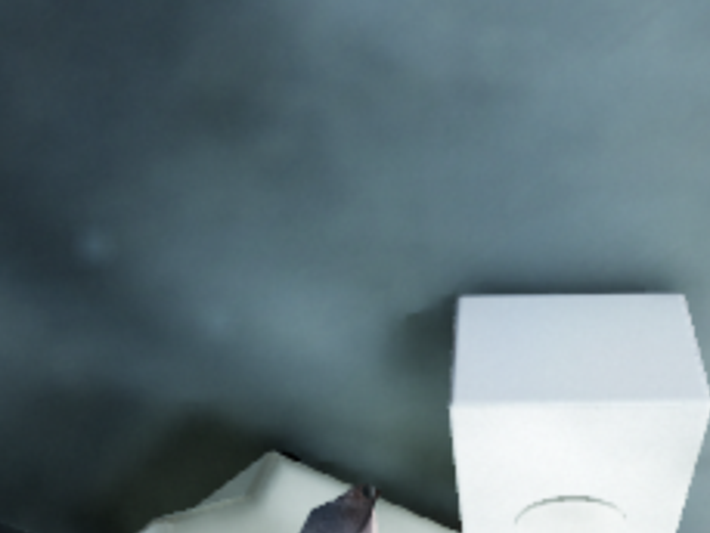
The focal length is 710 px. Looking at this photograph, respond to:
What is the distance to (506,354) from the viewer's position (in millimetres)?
110

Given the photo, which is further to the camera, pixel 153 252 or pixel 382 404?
pixel 382 404

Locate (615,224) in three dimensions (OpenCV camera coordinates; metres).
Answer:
(0.041, -0.006, 0.105)

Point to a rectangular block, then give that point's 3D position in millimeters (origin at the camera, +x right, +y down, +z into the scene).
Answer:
(550,522), at (34, 43, 124)

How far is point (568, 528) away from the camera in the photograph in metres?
0.125

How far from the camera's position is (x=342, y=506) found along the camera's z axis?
115 millimetres

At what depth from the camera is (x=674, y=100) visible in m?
0.088

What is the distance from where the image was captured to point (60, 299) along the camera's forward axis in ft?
0.450

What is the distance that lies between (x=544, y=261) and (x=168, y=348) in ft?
0.236

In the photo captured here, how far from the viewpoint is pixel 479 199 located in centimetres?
10.6

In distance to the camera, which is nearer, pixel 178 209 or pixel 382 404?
pixel 178 209

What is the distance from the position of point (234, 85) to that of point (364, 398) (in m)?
0.073

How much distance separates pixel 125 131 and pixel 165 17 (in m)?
0.021

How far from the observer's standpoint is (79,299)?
136mm

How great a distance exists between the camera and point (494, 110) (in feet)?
0.308

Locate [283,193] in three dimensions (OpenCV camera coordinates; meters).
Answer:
(-0.010, -0.011, 0.111)

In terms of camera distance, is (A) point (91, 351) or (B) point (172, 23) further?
(A) point (91, 351)
